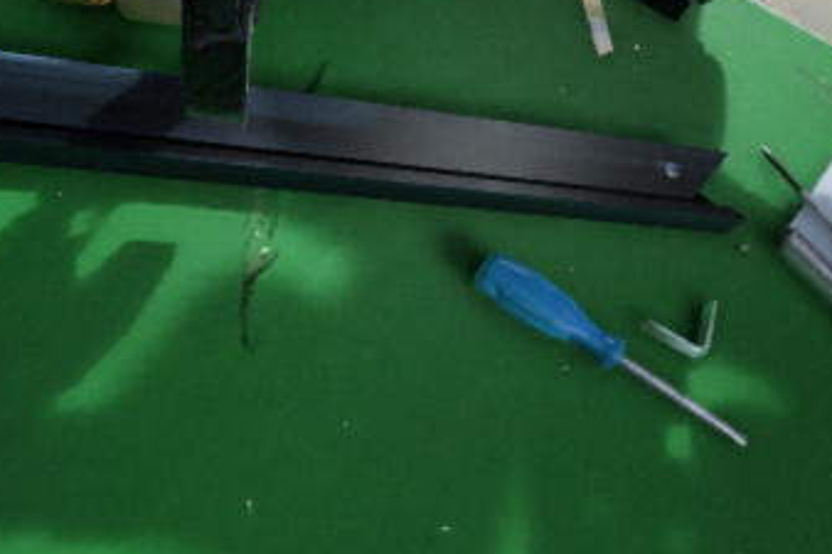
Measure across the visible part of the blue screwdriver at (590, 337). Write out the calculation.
True size ≈ 19.0 cm
Endpoints: (481, 265), (745, 441)
Size in the image = √((745 - 481)² + (441 - 265)²) = 317 px
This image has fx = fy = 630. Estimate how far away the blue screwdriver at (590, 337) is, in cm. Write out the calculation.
Distance from the camera = focal length × true size / size in the image = 630 × 19.0 / 317 = 37.8 cm
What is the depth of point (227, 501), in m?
0.29
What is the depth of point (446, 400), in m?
0.34
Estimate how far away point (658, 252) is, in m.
0.43
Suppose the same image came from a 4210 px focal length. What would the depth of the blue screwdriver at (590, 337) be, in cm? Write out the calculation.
Distance from the camera = focal length × true size / size in the image = 4210 × 19.0 / 317 = 252.3 cm
